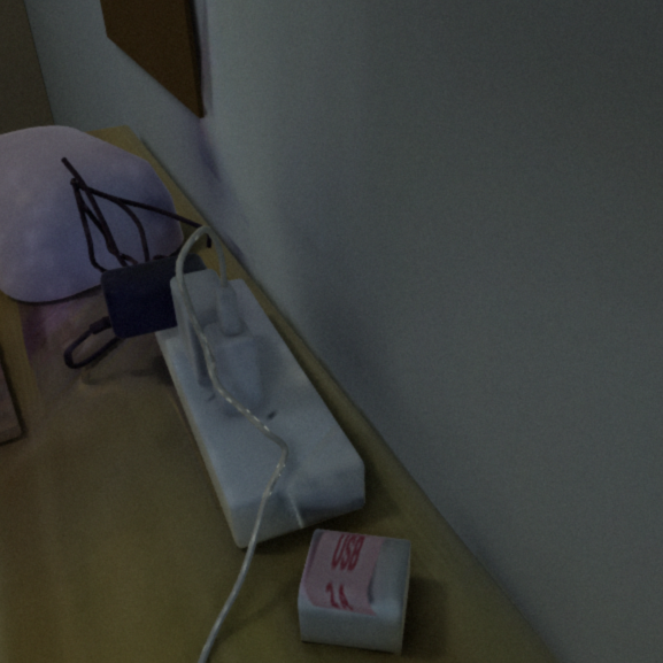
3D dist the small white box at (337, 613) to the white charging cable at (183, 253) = 6.0in.
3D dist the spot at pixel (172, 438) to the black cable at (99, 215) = 6.8in.
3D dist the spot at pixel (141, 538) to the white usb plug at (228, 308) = 4.5in.
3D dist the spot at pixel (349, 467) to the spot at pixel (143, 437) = 5.2in.
